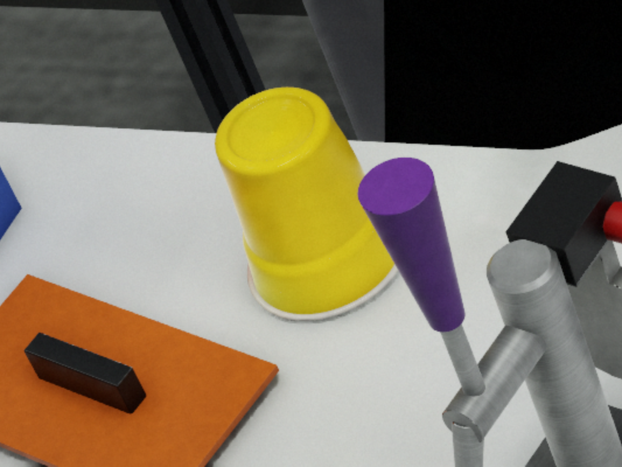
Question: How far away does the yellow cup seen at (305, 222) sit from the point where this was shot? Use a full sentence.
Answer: The distance between the lens and the yellow cup seen at (305, 222) is 4.0 feet.

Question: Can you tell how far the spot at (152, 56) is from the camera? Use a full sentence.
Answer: In camera coordinates, the spot at (152, 56) has a depth of 8.5 feet.

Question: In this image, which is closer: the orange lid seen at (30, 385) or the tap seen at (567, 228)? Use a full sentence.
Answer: For the orange lid seen at (30, 385) versus the tap seen at (567, 228), closer to the camera is the tap.

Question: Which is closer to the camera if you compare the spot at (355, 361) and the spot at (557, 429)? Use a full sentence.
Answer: In the comparison between the spot at (355, 361) and the spot at (557, 429), the closer to the camera is the spot at (557, 429).

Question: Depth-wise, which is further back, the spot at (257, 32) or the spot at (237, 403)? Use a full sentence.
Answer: Depth comparison of the spot at (257, 32) and the spot at (237, 403): the farther is the spot at (257, 32).

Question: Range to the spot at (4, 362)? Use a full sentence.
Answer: The distance from the camera to the spot at (4, 362) is 4.2 feet.

